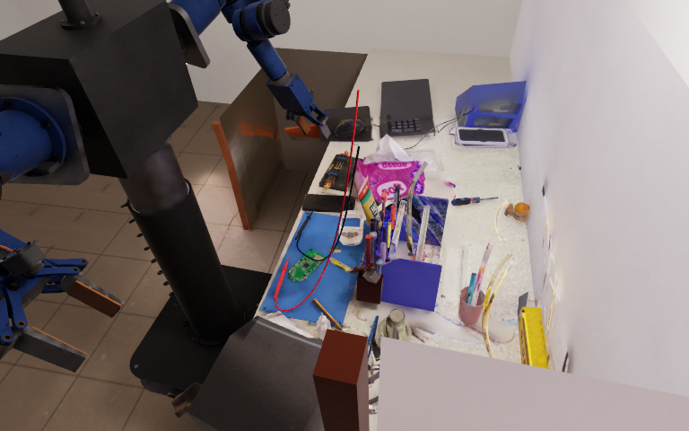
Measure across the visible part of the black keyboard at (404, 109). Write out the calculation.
Physical span ≈ 19.7 cm
Endpoints: (380, 111), (432, 107)
Span in pixels = √((432 - 380)² + (111 - 107)²) = 52 px
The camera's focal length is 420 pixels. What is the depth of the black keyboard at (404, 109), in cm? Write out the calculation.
Depth = focal length · physical span / span in pixels = 420 · 19.7 / 52 = 159.1 cm
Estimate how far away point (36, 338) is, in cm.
37.8
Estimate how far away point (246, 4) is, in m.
1.108
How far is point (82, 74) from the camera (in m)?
0.694
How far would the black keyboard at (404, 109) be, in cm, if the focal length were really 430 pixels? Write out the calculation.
Depth = focal length · physical span / span in pixels = 430 · 19.7 / 52 = 162.9 cm
